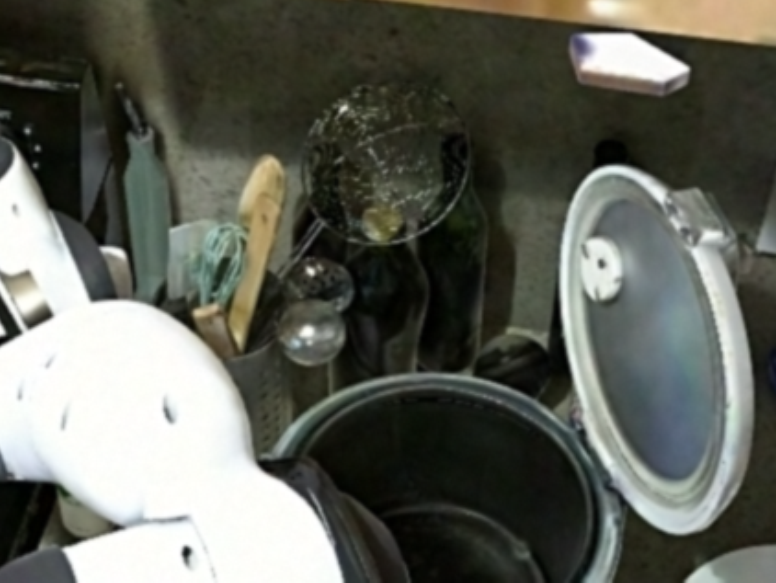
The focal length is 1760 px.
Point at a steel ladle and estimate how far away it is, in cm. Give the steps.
Position in the image: (304, 333)
Edge pixels: (279, 320), (327, 361)
Size in pixels = √((327 − 279)² + (361 − 320)²) = 63 px
True size ≈ 5.3 cm
Depth = focal length × true size ÷ size in pixels = 1760 × 5.3 ÷ 63 = 148.1 cm
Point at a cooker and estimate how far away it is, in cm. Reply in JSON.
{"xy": [627, 365], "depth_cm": 130.8}
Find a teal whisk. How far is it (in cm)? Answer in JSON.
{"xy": [225, 297], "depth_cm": 152.3}
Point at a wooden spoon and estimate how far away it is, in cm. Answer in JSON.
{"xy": [256, 238], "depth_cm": 147.2}
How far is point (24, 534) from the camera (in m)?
1.547
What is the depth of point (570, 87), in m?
1.512
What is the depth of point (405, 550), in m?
1.460
